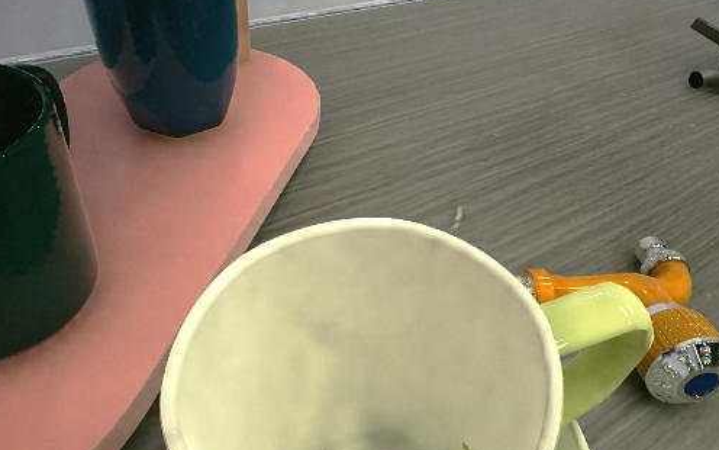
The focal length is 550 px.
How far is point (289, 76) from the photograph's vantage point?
1.359ft

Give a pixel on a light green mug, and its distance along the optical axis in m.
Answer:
[347, 394], 0.195 m

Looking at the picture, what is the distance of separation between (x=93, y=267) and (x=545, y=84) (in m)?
0.418

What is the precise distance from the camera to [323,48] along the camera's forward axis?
0.530 meters

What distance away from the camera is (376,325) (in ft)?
0.561

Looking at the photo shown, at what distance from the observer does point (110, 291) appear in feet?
0.793

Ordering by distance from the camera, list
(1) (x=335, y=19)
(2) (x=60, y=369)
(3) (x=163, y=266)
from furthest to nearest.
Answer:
(1) (x=335, y=19)
(3) (x=163, y=266)
(2) (x=60, y=369)

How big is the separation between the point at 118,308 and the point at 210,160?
11.7cm

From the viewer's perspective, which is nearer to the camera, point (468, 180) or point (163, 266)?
point (163, 266)

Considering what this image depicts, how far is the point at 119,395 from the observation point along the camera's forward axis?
0.665 ft

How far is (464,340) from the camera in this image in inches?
6.09

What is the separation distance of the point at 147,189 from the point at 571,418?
0.239 meters

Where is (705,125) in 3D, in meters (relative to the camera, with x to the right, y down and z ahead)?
(0.291, -0.083, 0.465)

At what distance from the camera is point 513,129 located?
1.433ft

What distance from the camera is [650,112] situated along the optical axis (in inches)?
18.74

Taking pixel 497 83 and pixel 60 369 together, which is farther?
pixel 497 83

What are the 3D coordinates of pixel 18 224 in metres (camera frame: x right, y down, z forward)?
(-0.114, 0.000, 0.181)

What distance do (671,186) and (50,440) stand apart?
1.318 ft
